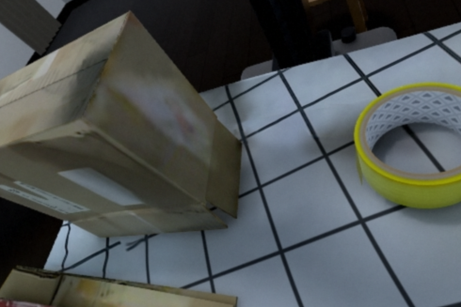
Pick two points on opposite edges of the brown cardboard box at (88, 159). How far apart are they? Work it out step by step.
Actual size ≈ 21.4 cm
Edge pixels: (15, 72), (149, 233)
Size in pixels = √((149 - 15)² + (233 - 72)²) = 209 px
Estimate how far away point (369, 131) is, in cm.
25.4
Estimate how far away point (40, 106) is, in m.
0.208
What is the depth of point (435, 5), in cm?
98.9
